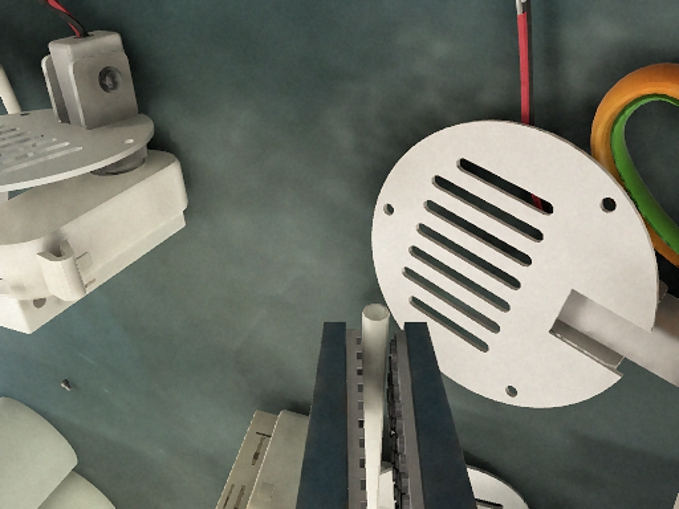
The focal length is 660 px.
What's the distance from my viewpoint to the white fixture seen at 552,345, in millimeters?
I'd estimate 180 millimeters.
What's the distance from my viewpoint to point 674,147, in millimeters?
I'd estimate 162 millimeters.
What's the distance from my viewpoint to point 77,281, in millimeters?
I'd estimate 194 millimeters.
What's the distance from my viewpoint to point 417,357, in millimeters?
I'd estimate 131 millimeters.
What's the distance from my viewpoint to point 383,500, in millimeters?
I'd estimate 288 millimeters.
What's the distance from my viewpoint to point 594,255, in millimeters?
I'd estimate 164 millimeters.
